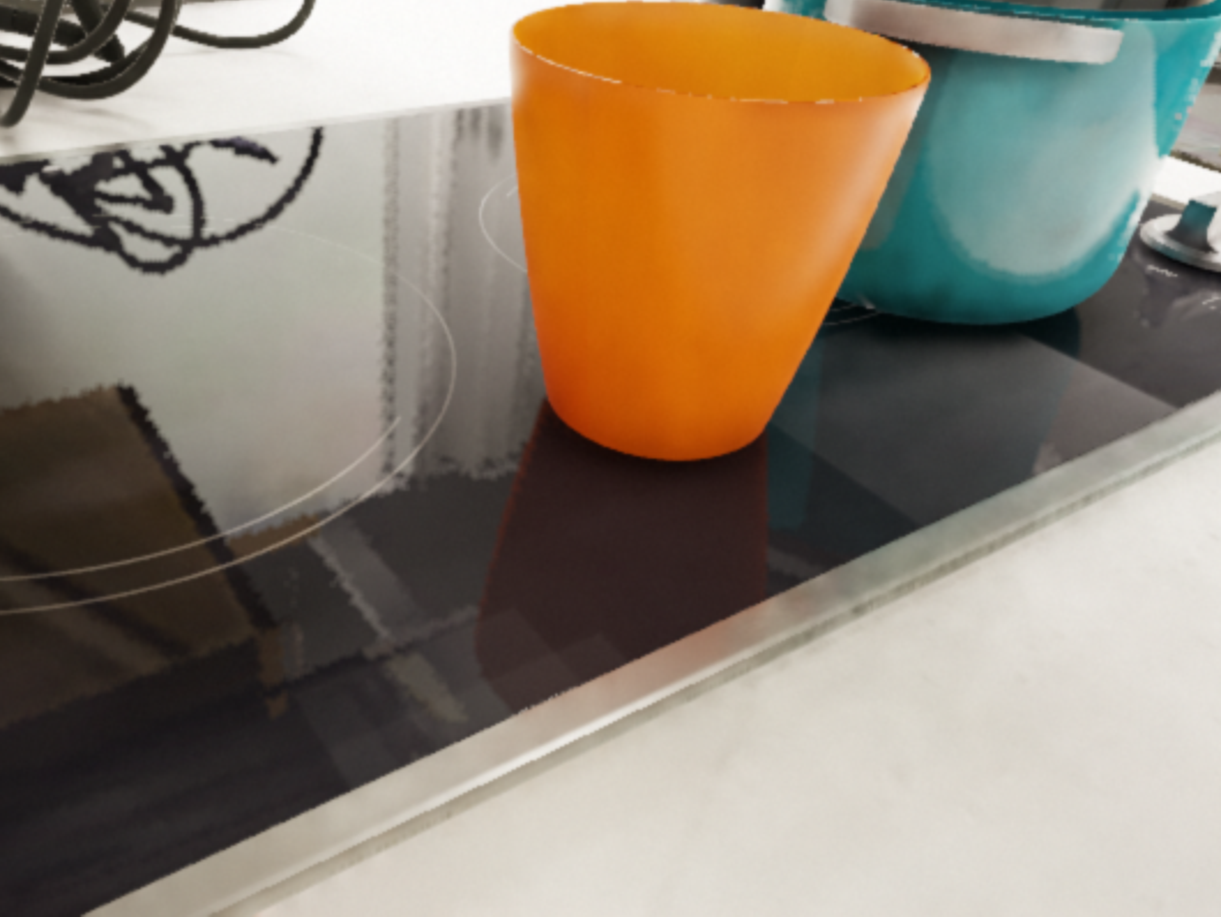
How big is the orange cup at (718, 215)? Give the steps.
True size ≈ 9.9 cm
Edges: (718, 4), (718, 455)
Apparent size = 455 - 4 = 451 px
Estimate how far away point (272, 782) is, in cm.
14.4
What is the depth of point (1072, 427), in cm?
23.5
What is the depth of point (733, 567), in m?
0.19
